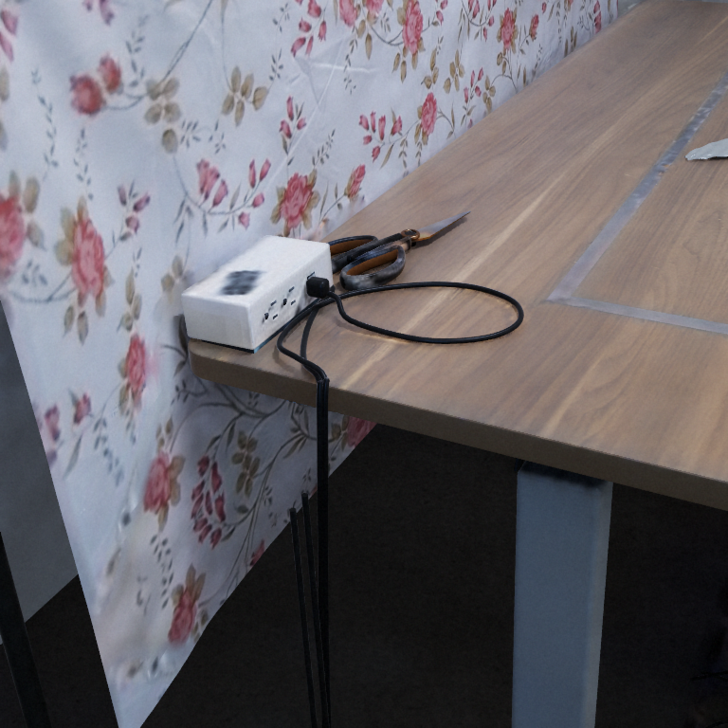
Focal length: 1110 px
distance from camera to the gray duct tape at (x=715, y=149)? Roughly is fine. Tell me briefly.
Somewhere near 52 inches.
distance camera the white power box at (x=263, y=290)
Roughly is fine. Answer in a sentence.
That's 37 inches.
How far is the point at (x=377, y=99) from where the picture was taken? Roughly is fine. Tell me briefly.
48 inches or so.
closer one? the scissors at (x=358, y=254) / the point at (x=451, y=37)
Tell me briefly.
The scissors at (x=358, y=254), I think.
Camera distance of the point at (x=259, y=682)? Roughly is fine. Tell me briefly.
Around 71 inches.
